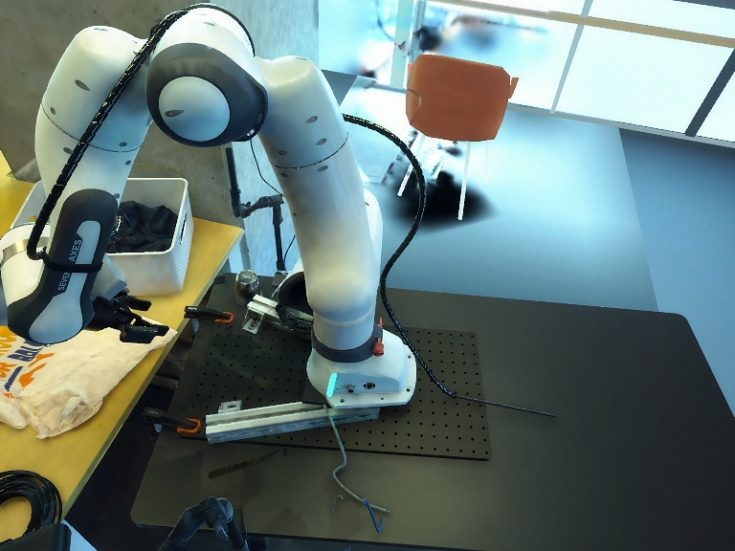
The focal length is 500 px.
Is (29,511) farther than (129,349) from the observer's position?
No

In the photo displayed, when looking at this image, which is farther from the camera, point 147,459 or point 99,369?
point 147,459

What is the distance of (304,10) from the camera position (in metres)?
1.619

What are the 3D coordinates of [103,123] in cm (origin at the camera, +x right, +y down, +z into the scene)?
(-29.1, -16.7, 55.3)

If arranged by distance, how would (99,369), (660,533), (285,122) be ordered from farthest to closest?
(99,369) → (660,533) → (285,122)

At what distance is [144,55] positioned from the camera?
529mm

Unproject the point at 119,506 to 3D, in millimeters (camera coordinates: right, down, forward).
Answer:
(-827, 769, 1667)

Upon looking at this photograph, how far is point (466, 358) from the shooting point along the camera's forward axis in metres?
1.127

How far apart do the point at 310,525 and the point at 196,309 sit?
52.5cm

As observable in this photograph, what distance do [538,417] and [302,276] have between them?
58.0 centimetres

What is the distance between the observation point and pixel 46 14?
1.136m

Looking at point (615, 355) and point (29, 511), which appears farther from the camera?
point (615, 355)

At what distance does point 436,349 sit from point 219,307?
0.521m

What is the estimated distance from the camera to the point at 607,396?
1.099 metres

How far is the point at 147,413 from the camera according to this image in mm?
949

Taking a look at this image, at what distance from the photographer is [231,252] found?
56.19 inches

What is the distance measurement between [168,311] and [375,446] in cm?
62.6

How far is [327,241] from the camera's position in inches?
26.81

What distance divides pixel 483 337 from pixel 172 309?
766 mm

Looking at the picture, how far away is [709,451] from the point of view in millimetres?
1026

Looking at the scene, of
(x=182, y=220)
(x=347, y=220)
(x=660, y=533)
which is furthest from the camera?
(x=182, y=220)

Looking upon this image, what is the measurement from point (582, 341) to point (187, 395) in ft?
2.970

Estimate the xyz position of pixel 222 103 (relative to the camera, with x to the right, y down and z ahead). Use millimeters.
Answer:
(-145, -172, 501)
